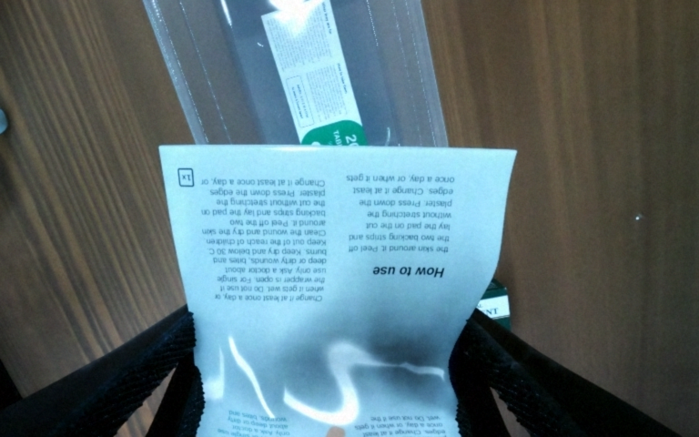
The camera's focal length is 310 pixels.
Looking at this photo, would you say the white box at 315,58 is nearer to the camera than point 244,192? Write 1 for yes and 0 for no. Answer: 0
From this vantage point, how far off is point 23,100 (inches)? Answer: 10.2 inches
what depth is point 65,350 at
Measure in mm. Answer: 308 millimetres
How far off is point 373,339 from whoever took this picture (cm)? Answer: 7.7 centimetres
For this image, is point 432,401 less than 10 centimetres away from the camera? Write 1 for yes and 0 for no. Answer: 1
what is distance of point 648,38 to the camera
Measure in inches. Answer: 9.6 inches
